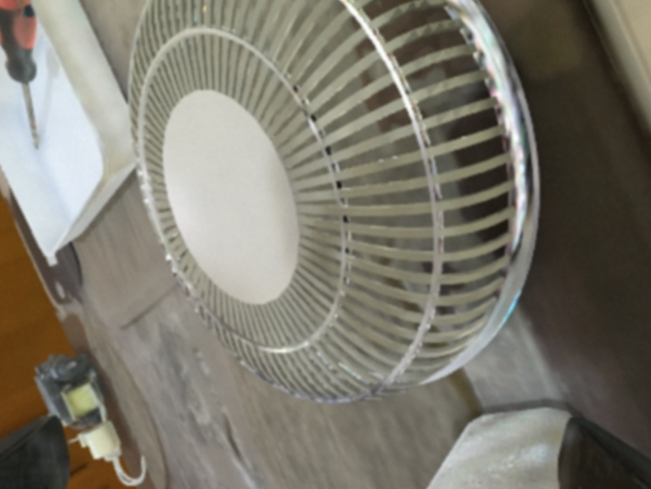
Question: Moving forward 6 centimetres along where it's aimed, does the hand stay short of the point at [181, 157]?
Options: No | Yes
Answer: Yes

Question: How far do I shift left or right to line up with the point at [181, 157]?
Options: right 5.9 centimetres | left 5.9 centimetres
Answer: left 5.9 centimetres

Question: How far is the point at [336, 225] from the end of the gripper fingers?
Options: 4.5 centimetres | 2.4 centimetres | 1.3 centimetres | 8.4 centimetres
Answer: 8.4 centimetres

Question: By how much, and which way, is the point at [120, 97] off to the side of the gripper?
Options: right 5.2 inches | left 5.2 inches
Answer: left 5.2 inches

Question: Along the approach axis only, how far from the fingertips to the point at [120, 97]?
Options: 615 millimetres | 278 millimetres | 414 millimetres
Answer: 278 millimetres

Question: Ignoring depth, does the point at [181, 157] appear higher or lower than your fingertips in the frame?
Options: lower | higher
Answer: higher

